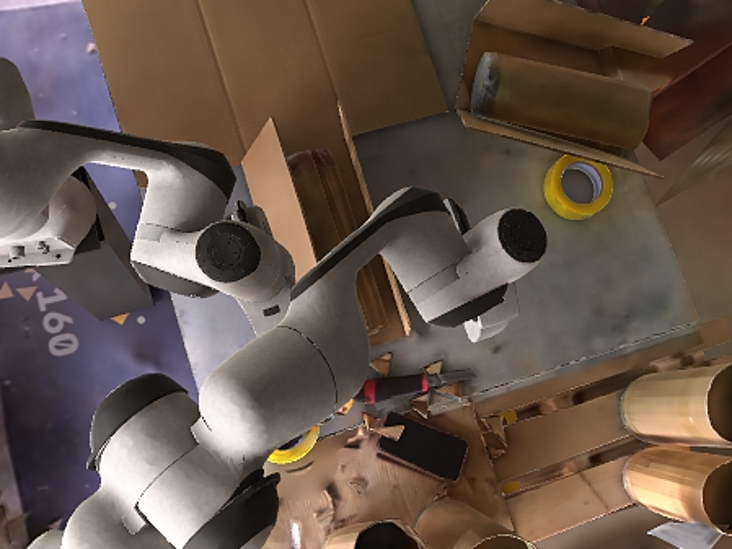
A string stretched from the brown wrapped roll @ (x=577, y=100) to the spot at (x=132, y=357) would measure 131 cm.
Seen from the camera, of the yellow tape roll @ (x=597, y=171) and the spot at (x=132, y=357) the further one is the spot at (x=132, y=357).
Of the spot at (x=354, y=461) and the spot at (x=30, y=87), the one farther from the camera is the spot at (x=30, y=87).
